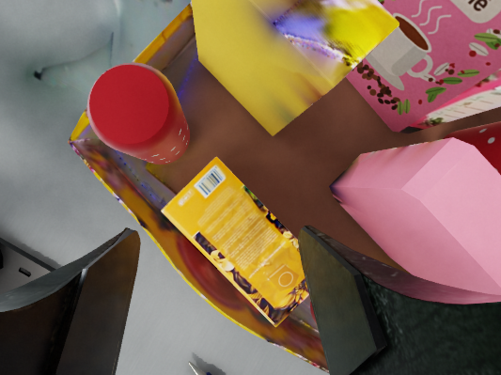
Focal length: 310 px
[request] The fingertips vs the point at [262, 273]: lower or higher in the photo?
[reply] higher
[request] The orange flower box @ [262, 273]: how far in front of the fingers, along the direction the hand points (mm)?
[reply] 28 millimetres
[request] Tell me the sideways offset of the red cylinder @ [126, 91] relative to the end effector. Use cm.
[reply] left 5.4 centimetres
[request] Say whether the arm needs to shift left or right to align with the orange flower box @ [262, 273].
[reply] right
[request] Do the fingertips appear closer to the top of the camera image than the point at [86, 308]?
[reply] yes
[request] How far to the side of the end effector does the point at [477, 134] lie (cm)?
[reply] right 23.1 centimetres
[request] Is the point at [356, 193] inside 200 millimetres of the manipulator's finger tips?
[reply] yes
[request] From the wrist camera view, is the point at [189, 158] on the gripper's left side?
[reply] yes
